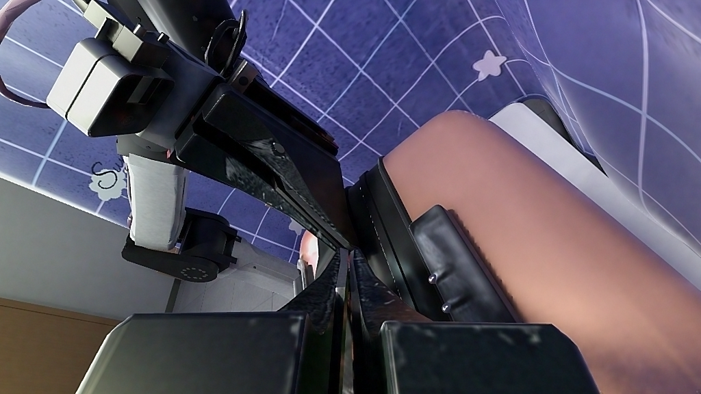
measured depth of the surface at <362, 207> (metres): 0.242
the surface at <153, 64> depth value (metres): 0.160
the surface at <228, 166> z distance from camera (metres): 0.189
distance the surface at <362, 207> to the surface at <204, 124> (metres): 0.125
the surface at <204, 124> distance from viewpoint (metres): 0.185
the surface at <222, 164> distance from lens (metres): 0.188
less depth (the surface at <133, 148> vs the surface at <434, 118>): surface at <434, 118>
